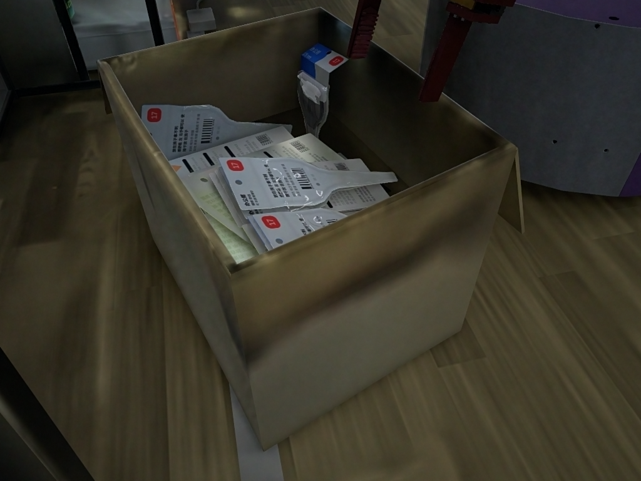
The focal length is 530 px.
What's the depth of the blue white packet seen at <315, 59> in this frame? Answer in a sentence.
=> Along the camera's viewing axis, the blue white packet seen at <315, 59> is 71.8 cm out.
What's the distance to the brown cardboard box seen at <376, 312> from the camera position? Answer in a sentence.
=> The brown cardboard box seen at <376, 312> has a depth from the camera of 52.4 cm.
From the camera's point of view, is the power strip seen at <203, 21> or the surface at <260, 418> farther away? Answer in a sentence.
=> Comparing the power strip seen at <203, 21> and the surface at <260, 418>, the more distant object is the power strip seen at <203, 21>.
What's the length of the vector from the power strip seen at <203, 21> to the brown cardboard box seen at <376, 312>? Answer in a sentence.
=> In the real scene, the power strip seen at <203, 21> and the brown cardboard box seen at <376, 312> are separated by 108.2 cm, point to point.
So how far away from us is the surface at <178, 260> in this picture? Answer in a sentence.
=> The depth of the surface at <178, 260> is 60.6 cm.
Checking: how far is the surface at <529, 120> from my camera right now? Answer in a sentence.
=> The surface at <529, 120> is at a depth of 76.4 cm.
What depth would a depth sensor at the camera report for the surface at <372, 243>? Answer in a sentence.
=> The distance between the camera and the surface at <372, 243> comes out to 44.3 cm.
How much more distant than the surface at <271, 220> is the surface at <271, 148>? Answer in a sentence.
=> Subtracting the depth of the surface at <271, 220> from that of the surface at <271, 148> gives 15.7 cm.
